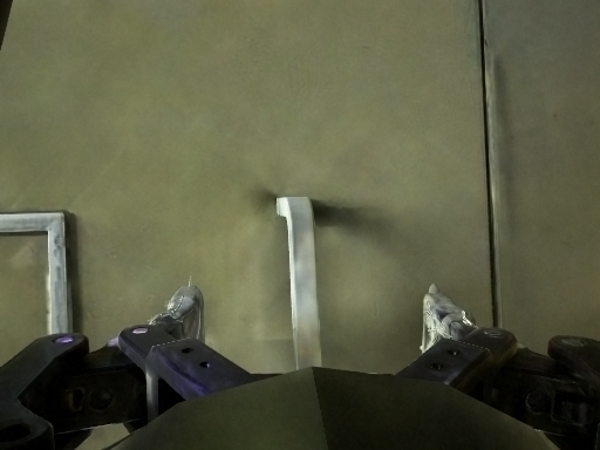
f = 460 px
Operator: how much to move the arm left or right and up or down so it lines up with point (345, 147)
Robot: right by 1.5 centimetres, up by 6.7 centimetres
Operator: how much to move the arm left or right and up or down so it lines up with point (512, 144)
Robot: right by 9.5 centimetres, up by 6.9 centimetres
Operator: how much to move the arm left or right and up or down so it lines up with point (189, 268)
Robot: left by 5.1 centimetres, up by 1.6 centimetres
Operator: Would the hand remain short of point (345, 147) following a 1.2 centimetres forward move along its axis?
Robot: yes
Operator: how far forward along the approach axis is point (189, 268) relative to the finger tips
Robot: approximately 1.0 centimetres
